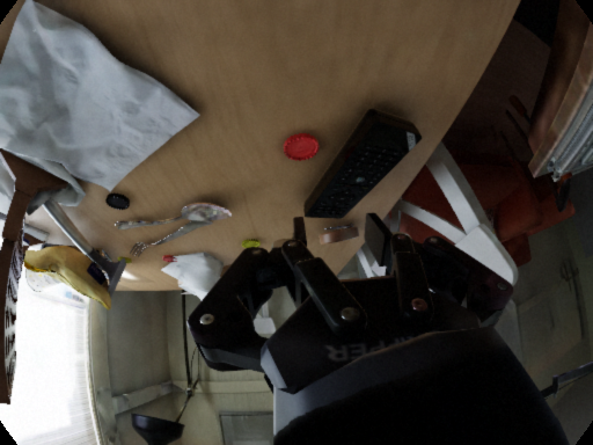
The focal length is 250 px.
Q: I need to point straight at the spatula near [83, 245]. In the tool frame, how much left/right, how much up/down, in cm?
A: It's 34.8cm left and 7.2cm down in the gripper's frame.
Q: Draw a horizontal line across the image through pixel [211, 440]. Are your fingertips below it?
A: No.
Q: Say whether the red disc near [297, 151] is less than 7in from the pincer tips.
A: yes
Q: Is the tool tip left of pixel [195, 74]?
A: no
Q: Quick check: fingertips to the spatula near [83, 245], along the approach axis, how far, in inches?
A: 3.6in more.
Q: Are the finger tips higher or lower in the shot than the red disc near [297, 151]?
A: In the shot, the finger tips appear lower than the red disc near [297, 151].
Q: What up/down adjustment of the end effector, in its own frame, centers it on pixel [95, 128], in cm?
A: The gripper's vertical error to pixel [95, 128], expressed in its own frame, is 8.5cm up.
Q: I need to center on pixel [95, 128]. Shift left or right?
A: Pixel [95, 128]? left.
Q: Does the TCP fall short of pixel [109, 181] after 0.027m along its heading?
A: yes
